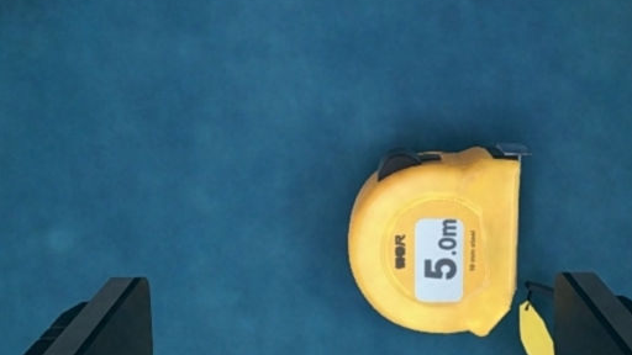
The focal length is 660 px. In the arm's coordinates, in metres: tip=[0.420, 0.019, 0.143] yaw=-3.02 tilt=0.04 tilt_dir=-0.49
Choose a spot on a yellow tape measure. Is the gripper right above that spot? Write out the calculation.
Yellow tape measure: pixel (425, 222)
Where the gripper would land: (361, 175)
Gap right in the image ≈ 0.023 m
Gap up in the image ≈ -0.010 m
Image right, in the arm's axes = (cos(yaw), sin(yaw)) = (cos(-3.02), sin(-3.02)) = (-0.993, -0.121)
Image up, in the arm's axes = (-sin(yaw), cos(yaw)) = (0.121, -0.993)
Move = gap right × image right + gap up × image up = 0.023 × (-0.993, -0.121) + (-0.010) × (0.121, -0.993) = (-0.024, 0.007) m
New position = tip + move = (0.420, 0.019) + (-0.024, 0.007) = (0.396, 0.026) m
Length of the move = √((-0.024)² + 0.007²) = 0.025 m
Lined up (within 0.02 m)? 0.025 ≥ 0.02, so no
